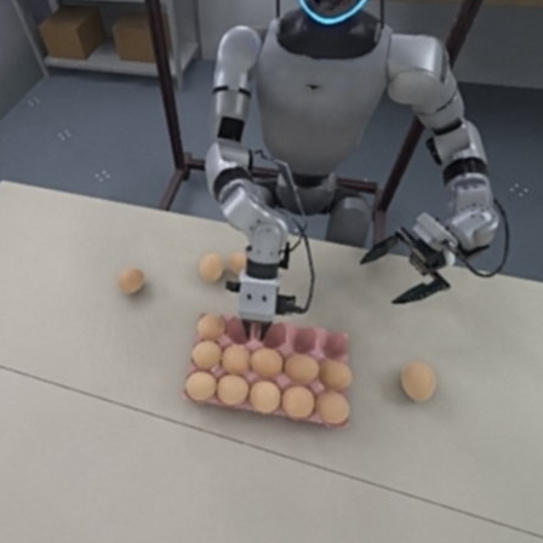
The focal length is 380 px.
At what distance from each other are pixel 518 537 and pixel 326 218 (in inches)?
55.22

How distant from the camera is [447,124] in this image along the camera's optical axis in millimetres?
697

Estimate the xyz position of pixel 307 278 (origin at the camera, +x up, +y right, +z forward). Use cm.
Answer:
(-1.0, 5.7, 72.9)

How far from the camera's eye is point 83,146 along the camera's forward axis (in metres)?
2.017

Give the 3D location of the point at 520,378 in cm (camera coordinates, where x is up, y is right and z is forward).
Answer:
(-15.9, 36.3, 65.9)

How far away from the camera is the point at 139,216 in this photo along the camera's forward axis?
0.784 metres

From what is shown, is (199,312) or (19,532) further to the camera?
(199,312)

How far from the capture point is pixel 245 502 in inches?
20.68

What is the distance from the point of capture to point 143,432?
556mm

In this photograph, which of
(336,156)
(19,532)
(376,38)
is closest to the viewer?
(19,532)

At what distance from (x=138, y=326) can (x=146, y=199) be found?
1325 millimetres

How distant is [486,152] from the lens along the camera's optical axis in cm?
213.3

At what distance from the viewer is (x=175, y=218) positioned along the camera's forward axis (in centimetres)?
78.6

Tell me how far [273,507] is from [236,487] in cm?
5.2

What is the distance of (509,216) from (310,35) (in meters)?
1.636

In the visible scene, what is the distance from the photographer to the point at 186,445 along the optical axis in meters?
0.554

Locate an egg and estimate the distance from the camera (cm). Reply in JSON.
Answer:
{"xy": [424, 381], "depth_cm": 59.7}

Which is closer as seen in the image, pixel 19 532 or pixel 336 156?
pixel 19 532
